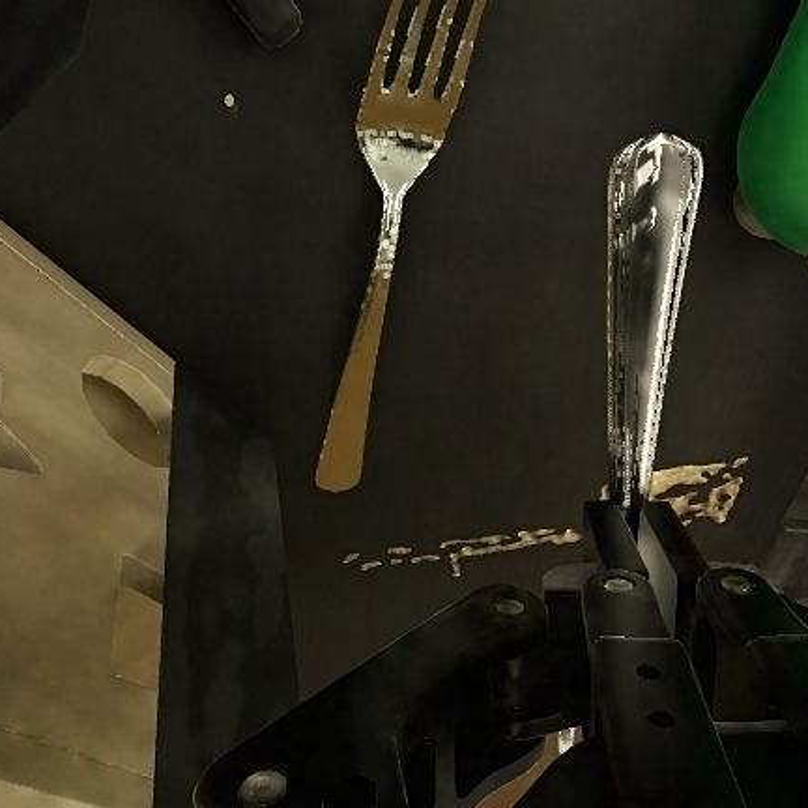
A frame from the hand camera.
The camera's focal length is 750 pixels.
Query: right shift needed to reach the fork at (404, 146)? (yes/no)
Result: no
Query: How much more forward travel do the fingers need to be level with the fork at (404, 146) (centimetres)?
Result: 6.5
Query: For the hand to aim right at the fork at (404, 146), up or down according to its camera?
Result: up
